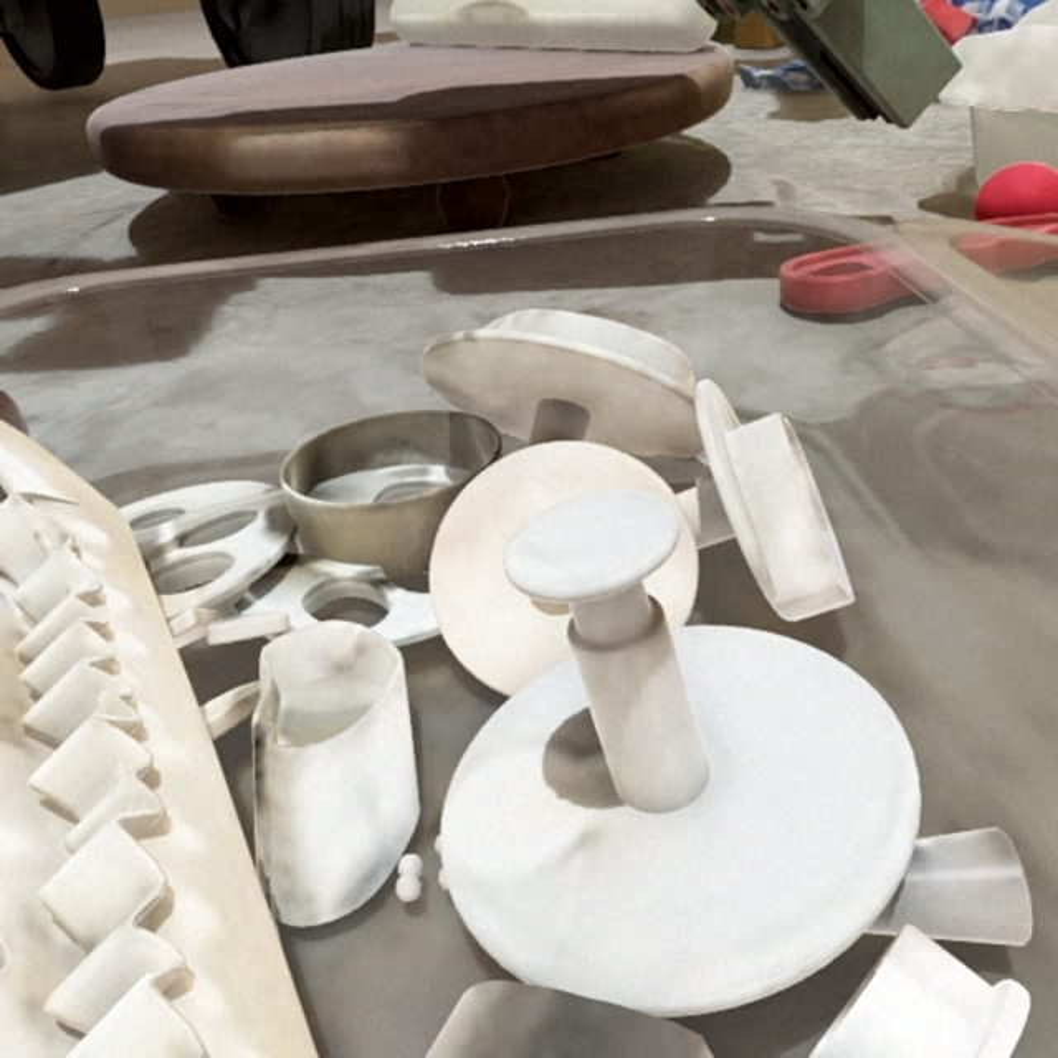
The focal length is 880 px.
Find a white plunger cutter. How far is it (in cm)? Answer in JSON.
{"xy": [757, 762], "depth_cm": 9.9}
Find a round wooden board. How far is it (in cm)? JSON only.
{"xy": [475, 118], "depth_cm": 28.4}
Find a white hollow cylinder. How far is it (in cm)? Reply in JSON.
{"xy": [328, 853], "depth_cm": 10.4}
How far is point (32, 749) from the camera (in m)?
0.103
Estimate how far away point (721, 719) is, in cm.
10.6
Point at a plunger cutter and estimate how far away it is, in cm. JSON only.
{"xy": [766, 471], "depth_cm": 12.5}
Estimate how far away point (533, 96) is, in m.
0.303
